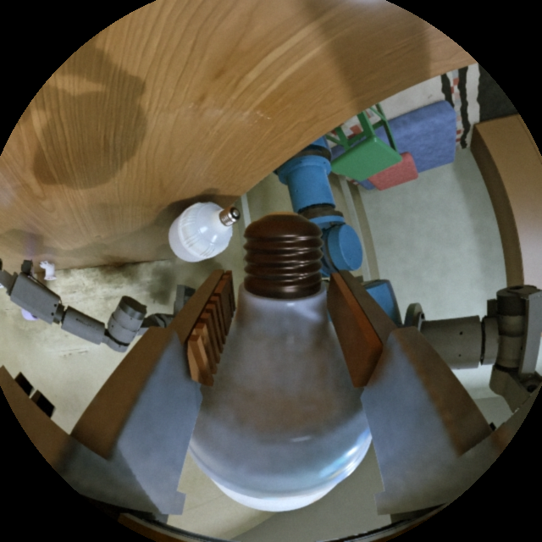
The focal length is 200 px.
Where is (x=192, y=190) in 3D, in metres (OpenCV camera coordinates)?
(-0.118, -0.122, 0.274)

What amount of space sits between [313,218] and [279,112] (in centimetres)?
25.5

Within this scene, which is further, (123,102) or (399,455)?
(123,102)

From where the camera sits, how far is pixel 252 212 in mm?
1013

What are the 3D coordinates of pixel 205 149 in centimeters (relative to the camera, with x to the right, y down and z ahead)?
(-7.3, -13.6, 19.0)

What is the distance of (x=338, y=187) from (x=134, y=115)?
188.3 cm

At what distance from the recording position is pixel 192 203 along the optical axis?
0.319m

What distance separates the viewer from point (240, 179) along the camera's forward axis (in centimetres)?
27.7

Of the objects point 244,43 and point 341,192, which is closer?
point 244,43

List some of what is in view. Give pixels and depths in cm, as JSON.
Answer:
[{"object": "large white led bulb", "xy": [195, 242], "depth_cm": 29.1}]

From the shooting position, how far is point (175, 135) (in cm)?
15.3

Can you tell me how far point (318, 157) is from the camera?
15.54 inches

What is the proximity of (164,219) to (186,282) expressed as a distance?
0.436m

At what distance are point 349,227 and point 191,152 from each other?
1.080 ft

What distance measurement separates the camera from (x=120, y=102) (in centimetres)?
8.9

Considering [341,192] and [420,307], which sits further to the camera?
[341,192]

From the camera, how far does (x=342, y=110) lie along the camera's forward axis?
0.152 metres

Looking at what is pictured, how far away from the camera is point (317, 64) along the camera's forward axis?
0.096 m
